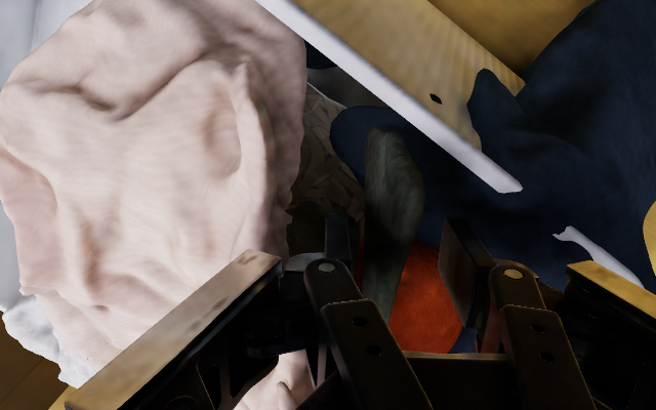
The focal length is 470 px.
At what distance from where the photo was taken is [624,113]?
184mm

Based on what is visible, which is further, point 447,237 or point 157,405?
point 447,237

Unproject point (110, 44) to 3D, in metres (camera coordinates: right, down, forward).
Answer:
(-0.077, -0.057, 0.167)

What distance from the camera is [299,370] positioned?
15.6cm

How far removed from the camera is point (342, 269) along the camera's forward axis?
124 mm

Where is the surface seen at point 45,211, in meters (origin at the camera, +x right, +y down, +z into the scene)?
(-0.108, 0.003, 0.179)

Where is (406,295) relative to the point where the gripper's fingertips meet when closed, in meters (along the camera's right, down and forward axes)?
(0.010, 0.026, 0.029)

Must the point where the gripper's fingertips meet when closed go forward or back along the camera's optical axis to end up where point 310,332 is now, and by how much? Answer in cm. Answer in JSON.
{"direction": "back", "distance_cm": 4.8}

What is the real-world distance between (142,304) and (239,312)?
0.100 metres

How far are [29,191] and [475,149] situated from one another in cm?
16.7

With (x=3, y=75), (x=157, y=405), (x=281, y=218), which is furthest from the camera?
(x=3, y=75)

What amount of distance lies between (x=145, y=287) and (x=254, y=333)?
91 millimetres

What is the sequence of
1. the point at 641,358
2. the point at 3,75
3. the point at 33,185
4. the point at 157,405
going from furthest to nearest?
the point at 3,75 → the point at 33,185 → the point at 641,358 → the point at 157,405

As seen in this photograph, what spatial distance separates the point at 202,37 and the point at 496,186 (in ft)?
0.365

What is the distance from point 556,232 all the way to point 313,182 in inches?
5.66

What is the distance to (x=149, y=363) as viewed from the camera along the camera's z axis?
84 millimetres

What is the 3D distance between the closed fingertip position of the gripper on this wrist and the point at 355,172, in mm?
52

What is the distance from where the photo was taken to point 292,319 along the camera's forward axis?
0.398 ft

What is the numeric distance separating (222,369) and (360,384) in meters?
0.037

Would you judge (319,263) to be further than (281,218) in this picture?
No

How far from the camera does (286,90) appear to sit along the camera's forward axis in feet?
0.524

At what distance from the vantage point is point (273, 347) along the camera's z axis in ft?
0.403

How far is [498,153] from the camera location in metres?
0.164

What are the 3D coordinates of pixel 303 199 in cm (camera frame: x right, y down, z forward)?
(-1.4, -0.3, 28.0)

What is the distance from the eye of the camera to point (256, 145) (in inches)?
5.36

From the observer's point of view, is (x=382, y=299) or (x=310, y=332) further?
(x=382, y=299)

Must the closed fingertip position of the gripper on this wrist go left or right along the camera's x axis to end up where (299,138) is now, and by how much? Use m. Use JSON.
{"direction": "left", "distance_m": 0.034}
